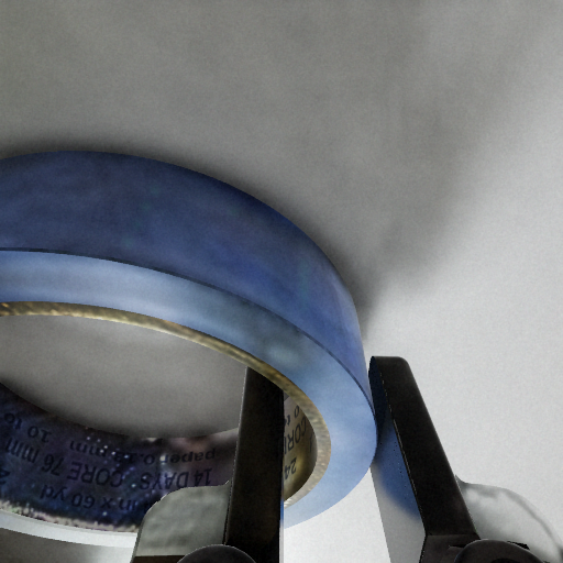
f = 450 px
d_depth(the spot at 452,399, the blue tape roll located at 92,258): 0.06 m
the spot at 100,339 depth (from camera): 0.10 m
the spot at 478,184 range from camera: 0.07 m
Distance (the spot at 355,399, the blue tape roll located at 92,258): 0.04 m
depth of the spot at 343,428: 0.08 m
